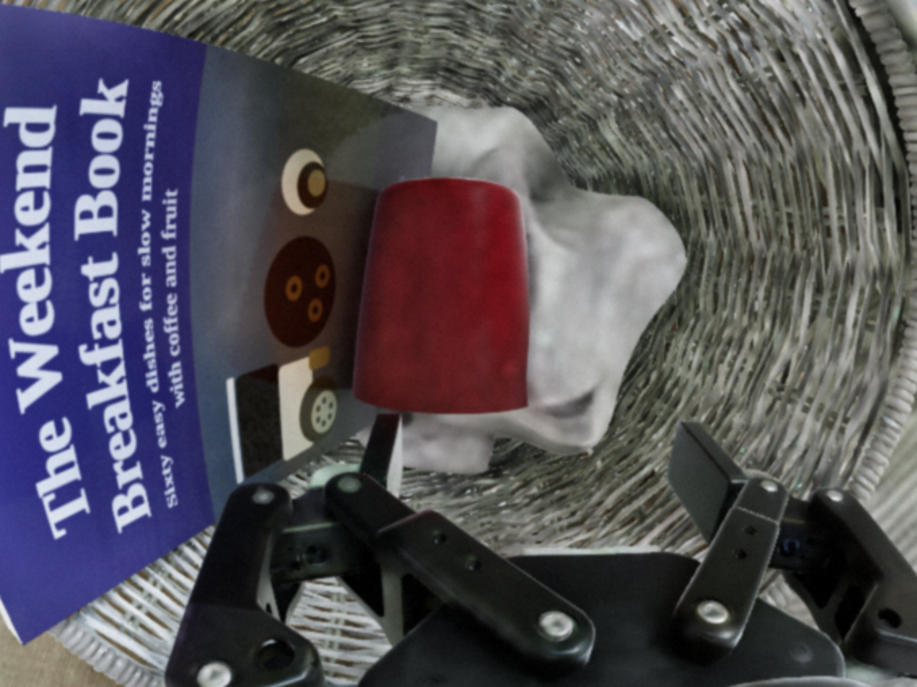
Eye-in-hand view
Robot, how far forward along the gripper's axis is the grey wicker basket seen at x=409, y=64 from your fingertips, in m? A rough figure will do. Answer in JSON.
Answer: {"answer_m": 0.14}
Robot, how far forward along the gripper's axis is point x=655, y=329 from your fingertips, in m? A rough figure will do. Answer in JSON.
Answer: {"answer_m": 0.07}
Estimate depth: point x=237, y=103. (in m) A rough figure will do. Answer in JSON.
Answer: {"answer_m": 0.13}
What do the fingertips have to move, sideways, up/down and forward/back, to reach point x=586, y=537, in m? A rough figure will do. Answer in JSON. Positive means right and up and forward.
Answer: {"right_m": 0.02, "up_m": -0.05, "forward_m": 0.01}
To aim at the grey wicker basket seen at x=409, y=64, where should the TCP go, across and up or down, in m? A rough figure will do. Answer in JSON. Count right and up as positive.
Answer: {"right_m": -0.05, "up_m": 0.14}
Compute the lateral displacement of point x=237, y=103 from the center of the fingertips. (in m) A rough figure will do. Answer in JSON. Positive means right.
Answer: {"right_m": -0.09}
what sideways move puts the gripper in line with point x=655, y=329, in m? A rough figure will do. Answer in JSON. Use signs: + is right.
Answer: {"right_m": 0.07}
